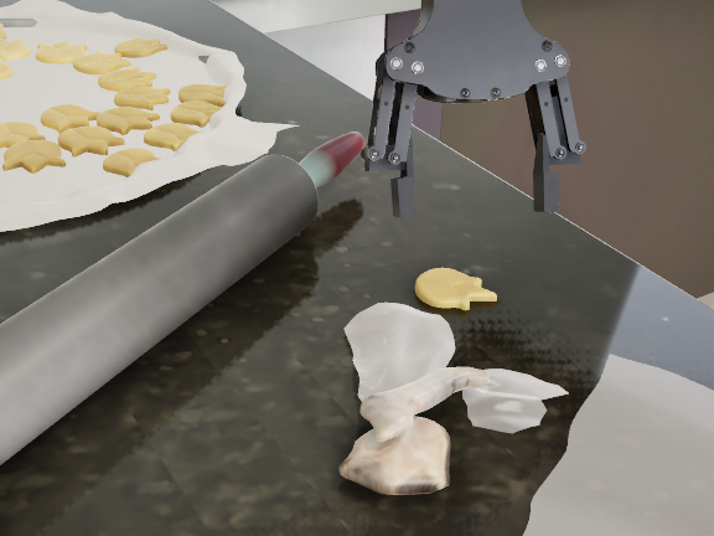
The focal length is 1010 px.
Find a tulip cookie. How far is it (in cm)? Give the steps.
Pixel: (465, 290)
Opposite edges: (415, 285), (493, 292)
Size in pixels = √((493 − 415)² + (292 − 285)²) = 78 px
Real size ≈ 4.3 cm
Depth = focal length × real size / size in pixels = 1010 × 4.3 / 78 = 55.7 cm
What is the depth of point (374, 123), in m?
0.488
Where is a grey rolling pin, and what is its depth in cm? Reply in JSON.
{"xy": [35, 352], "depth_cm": 43.0}
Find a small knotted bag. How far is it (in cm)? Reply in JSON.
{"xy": [391, 374], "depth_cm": 47.3}
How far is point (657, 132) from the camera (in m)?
1.753
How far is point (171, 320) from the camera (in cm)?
49.7
